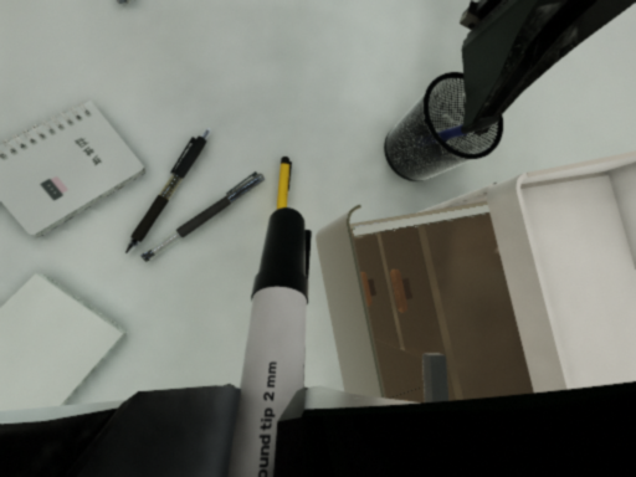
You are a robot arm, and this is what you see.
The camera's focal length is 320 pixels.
Should the TCP slide left or right to align with the white notepad at column 34, row 164?
a. right
b. left

b

What planar nudge makes the fingers point straight at the dark grey slim bar at column 431, row 383?
a. left: 8 centimetres, up: 9 centimetres
b. left: 8 centimetres, down: 9 centimetres
c. right: 8 centimetres, up: 9 centimetres
d. right: 8 centimetres, down: 9 centimetres

d

What forward advance puts the fingertips level with the black pen at column 149, row 219?
a. 23 centimetres
b. 12 centimetres

a

How close are the fingertips to the blue pen at column 463, row 131, distance-wise?
a. 57 centimetres
b. 110 centimetres
c. 30 centimetres

c

